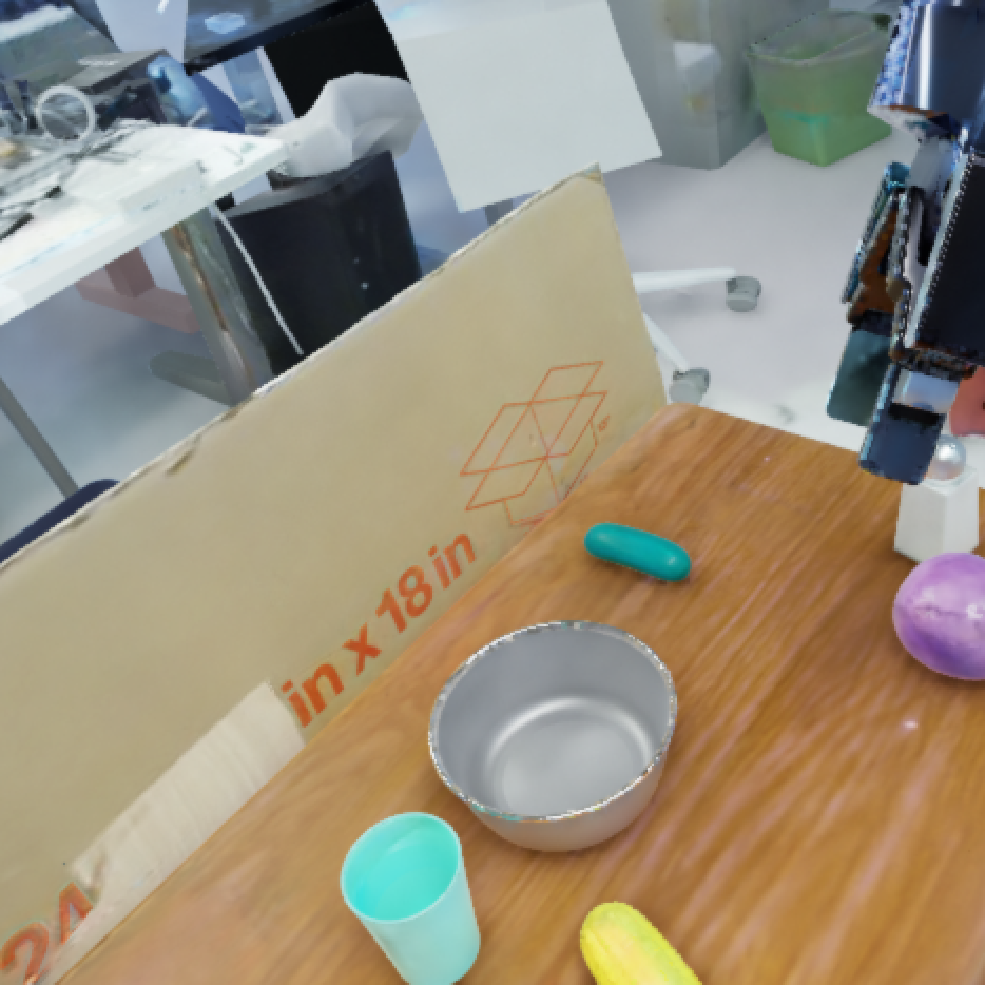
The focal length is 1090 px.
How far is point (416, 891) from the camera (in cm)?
48.9
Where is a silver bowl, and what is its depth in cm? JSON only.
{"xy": [564, 716], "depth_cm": 57.8}
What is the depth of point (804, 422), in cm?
201.9
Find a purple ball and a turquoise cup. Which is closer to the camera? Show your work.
Purple ball: pixel (983, 606), depth ≈ 52.5 cm
Turquoise cup: pixel (387, 870), depth ≈ 47.4 cm
Compare the depths: 47.4 < 52.5
Closer: turquoise cup
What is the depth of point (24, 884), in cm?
50.4
